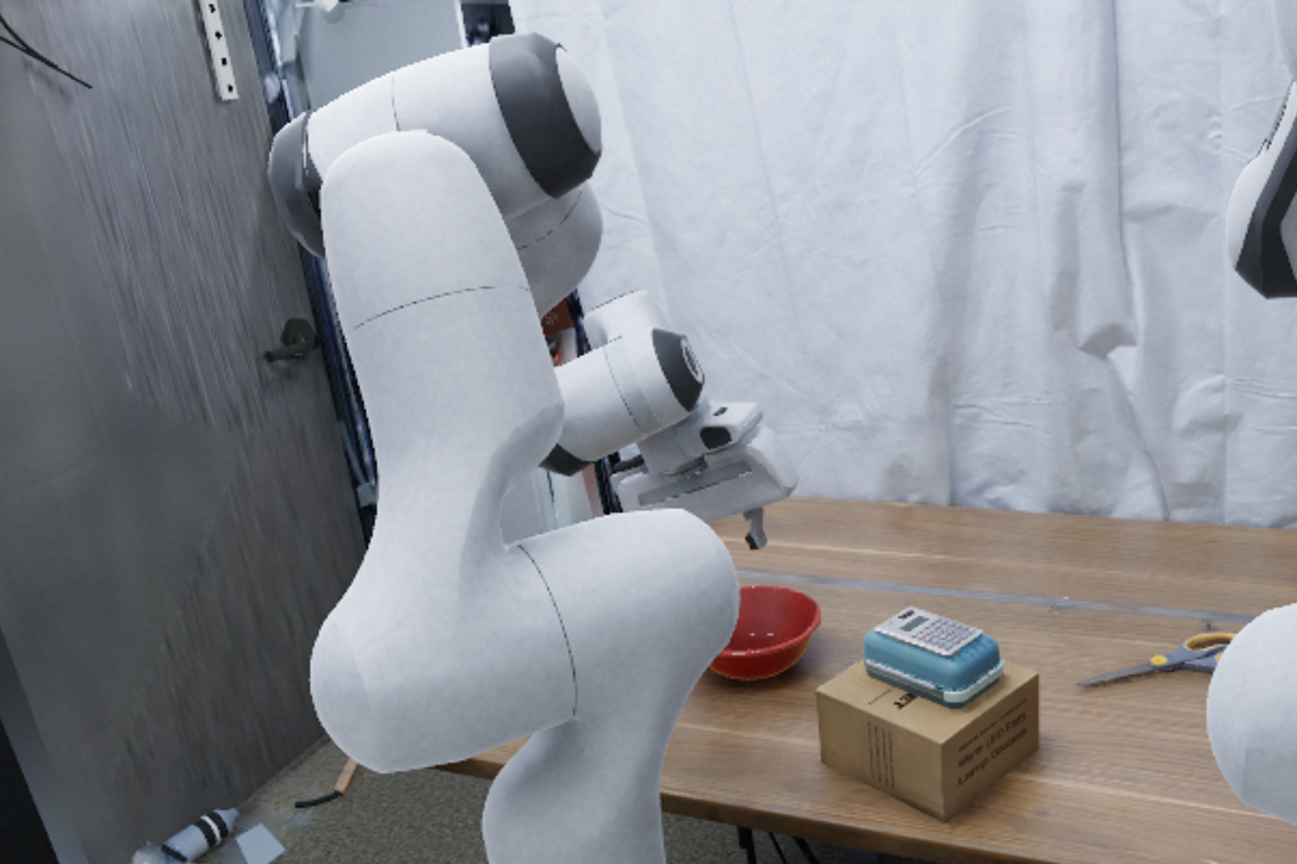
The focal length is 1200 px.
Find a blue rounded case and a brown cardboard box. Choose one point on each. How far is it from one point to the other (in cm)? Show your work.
Blue rounded case: pixel (966, 669), depth ≈ 106.5 cm
Brown cardboard box: pixel (987, 744), depth ≈ 108.4 cm
Difference in the image plane ≈ 7.5 cm
Depth difference = 108.4 - 106.5 = 1.9 cm
Total distance = √(difference in the image plane² + depth difference²) = √(7.5² + 1.9²) = 7.7 cm
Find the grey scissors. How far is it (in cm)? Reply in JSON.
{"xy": [1177, 662], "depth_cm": 126.0}
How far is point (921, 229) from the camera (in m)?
1.571
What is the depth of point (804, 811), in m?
1.100
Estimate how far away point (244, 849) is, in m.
2.541
